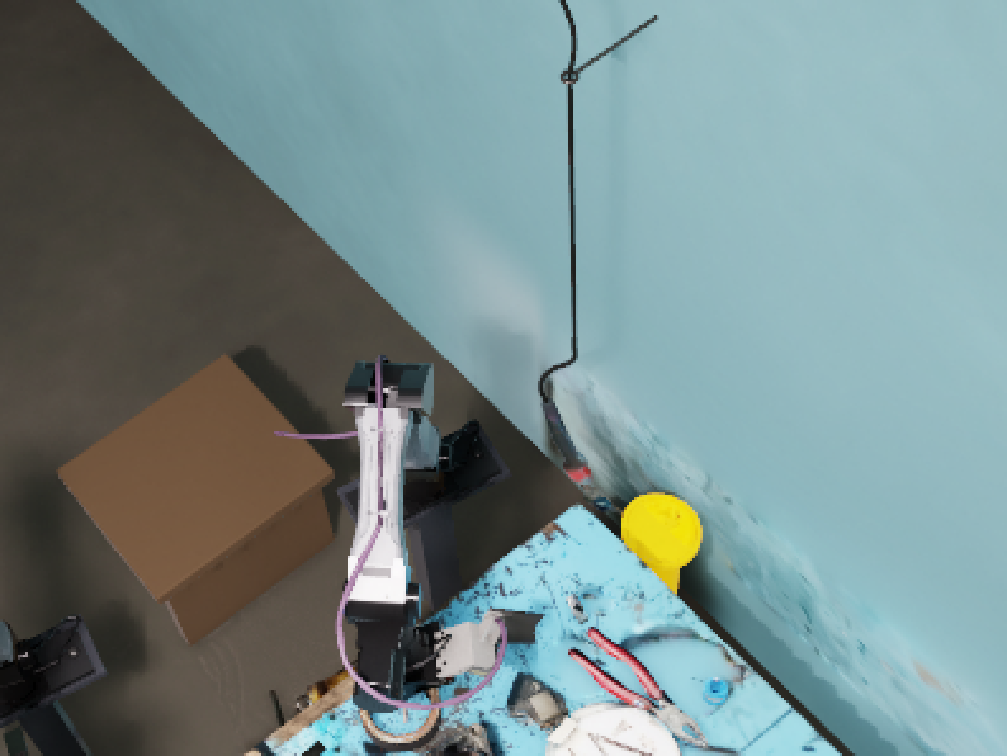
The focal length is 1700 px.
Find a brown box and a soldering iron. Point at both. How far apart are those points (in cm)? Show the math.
Brown box: at (214, 544), depth ≈ 253.4 cm
Soldering iron: at (556, 427), depth ≈ 229.1 cm
Gap across the image ≈ 50.4 cm
Depth gap = 253.4 − 229.1 = 24.3 cm
Distance = √(gap across the image² + depth gap²) = √(50.4² + 24.3²) = 56.0 cm
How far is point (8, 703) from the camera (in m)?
2.273
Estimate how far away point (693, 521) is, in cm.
237.5
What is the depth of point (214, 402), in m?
2.679
